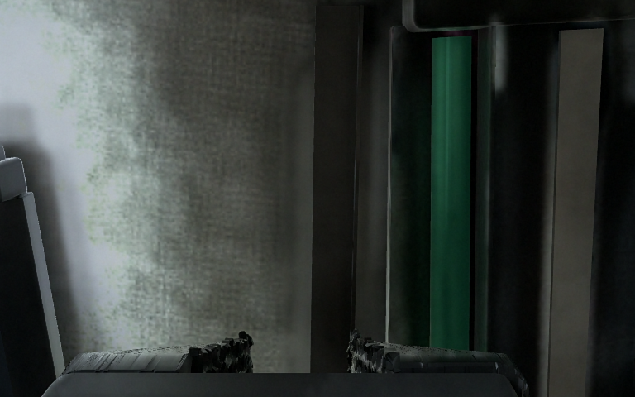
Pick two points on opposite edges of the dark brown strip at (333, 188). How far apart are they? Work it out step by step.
Actual size: about 1.4 cm
Edge pixels: (312, 188), (358, 189)
Apparent size = sqrt((358 - 312)^2 + (189 - 188)^2) = 46 px
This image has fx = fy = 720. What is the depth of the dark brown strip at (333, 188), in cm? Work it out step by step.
Distance from the camera = focal length * actual size / apparent size = 720 * 1.4 / 46 = 21.9 cm
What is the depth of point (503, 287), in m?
0.184
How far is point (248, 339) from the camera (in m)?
0.179
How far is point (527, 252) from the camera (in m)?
0.182
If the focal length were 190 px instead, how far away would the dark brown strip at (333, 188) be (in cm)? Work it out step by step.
Distance from the camera = focal length * actual size / apparent size = 190 * 1.4 / 46 = 5.8 cm
